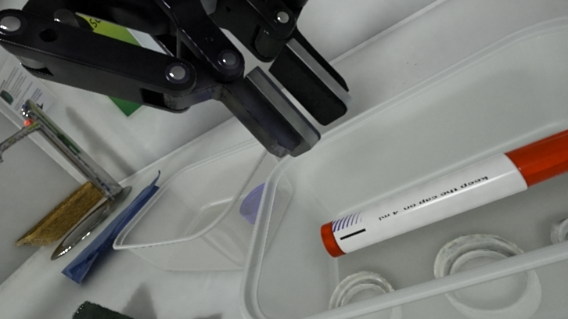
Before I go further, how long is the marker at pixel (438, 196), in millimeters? 97 millimetres
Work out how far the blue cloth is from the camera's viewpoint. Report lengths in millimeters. 428 millimetres
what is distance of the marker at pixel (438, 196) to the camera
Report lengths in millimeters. 142 millimetres
